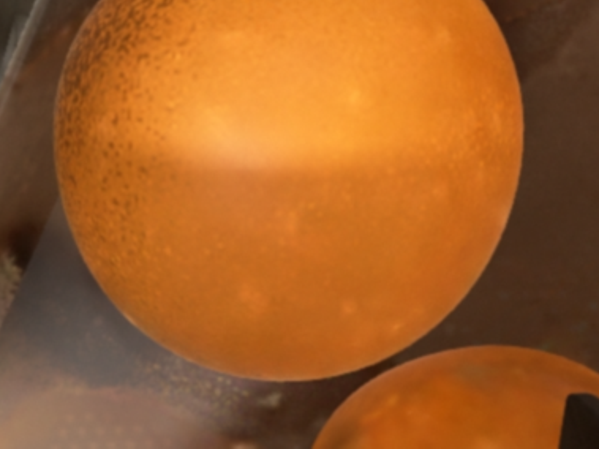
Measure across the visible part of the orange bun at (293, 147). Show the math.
Actual size ≈ 8.9 cm
Opposite edges: (54, 147), (522, 147)
Size in the image = 522 - 54 = 468 px
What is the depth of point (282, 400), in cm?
21.3
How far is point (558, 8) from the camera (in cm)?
19.6
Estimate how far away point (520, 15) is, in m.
0.196
